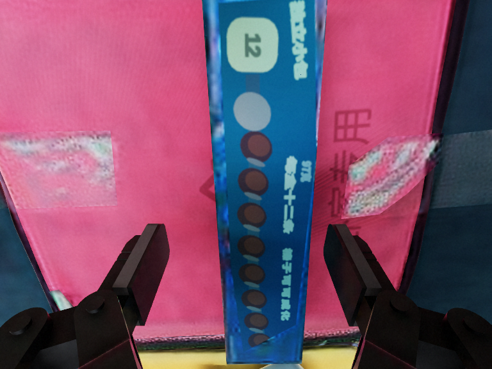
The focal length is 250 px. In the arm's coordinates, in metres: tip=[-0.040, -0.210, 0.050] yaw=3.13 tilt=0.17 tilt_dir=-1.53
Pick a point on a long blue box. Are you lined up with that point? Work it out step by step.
Long blue box: at (264, 86)
Where the gripper would land: (246, 227)
Gap right in the image ≈ 0.008 m
Gap up in the image ≈ 0.068 m
Image right, in the arm's axes = (cos(yaw), sin(yaw)) = (cos(3.13), sin(3.13)) = (-1.000, 0.012)
Image up, in the arm's axes = (-sin(yaw), cos(yaw)) = (-0.012, -1.000)
Move = gap right × image right + gap up × image up = 0.008 × (-1.000, 0.012) + 0.068 × (-0.012, -1.000) = (-0.009, -0.068) m
New position = tip + move = (-0.040, -0.210) + (-0.009, -0.068) = (-0.049, -0.278) m
Distance to move = √((-0.009)² + (-0.068)²) = 0.069 m
Lined up (within 0.02 m)? 0.069 ≥ 0.02, so no
